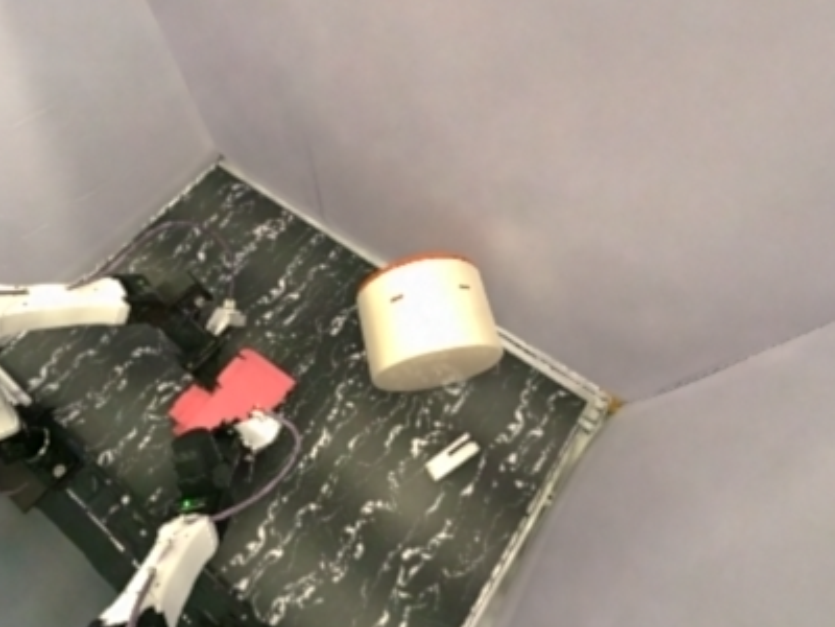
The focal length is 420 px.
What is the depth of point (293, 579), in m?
0.762
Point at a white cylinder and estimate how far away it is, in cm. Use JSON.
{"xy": [401, 310], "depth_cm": 69.5}
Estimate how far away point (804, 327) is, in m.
0.501
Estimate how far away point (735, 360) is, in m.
0.606
